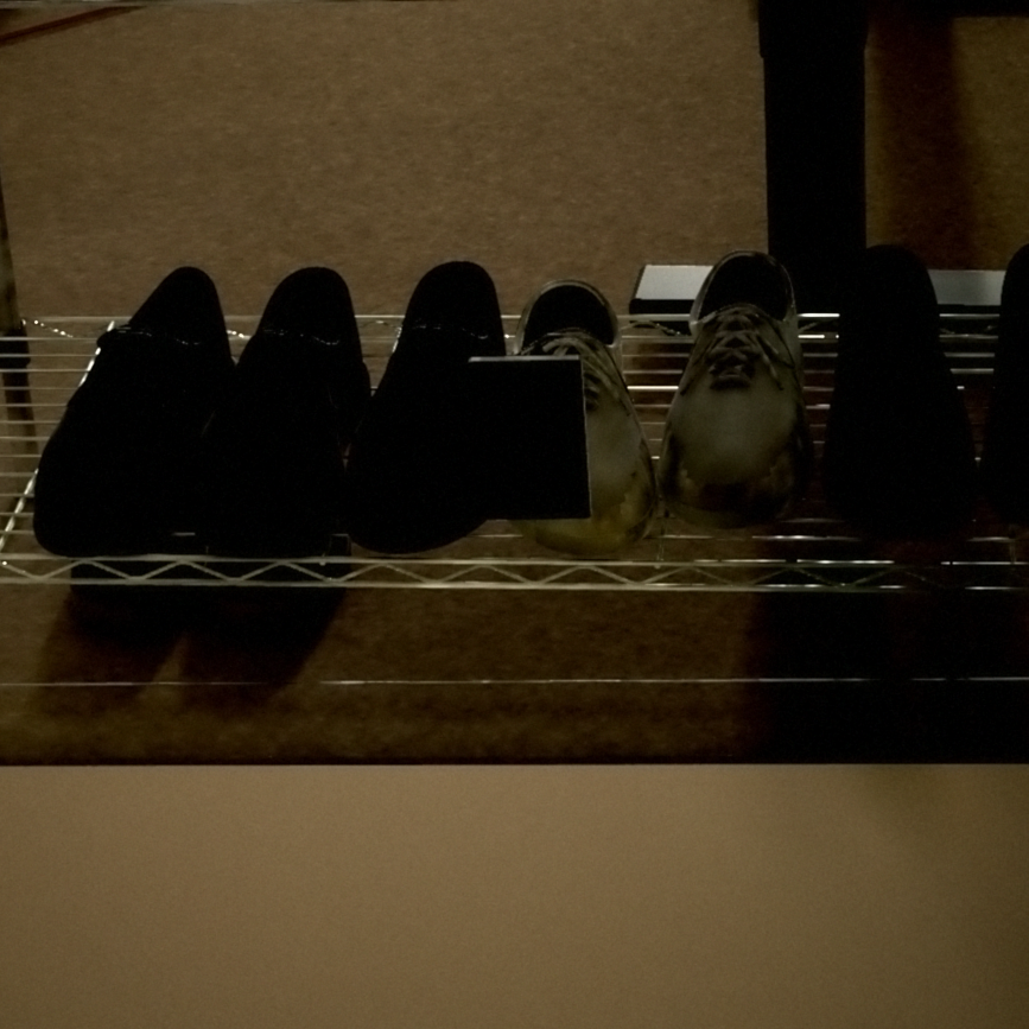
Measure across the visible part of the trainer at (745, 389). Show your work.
True size ≈ 9.1 cm
Edge pixels: (677, 389), (803, 389)
Size in pixels = 803 - 677 = 126 px
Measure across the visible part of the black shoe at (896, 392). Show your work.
True size ≈ 8.8 cm
Edge pixels: (833, 392), (958, 392)
Size in pixels = 958 - 833 = 125 px
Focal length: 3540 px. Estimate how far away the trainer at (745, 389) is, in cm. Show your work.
Depth = focal length · true size / size in pixels = 3540 · 9.1 / 126 = 255.7 cm
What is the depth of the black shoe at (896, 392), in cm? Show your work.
Depth = focal length · true size / size in pixels = 3540 · 8.8 / 125 = 249.2 cm
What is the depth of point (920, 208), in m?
3.32
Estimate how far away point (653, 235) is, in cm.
331.2
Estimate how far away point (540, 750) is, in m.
2.53
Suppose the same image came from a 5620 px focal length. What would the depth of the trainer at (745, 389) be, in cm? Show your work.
Depth = focal length · true size / size in pixels = 5620 · 9.1 / 126 = 405.9 cm
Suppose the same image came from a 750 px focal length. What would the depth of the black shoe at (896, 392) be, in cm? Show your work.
Depth = focal length · true size / size in pixels = 750 · 8.8 / 125 = 52.8 cm
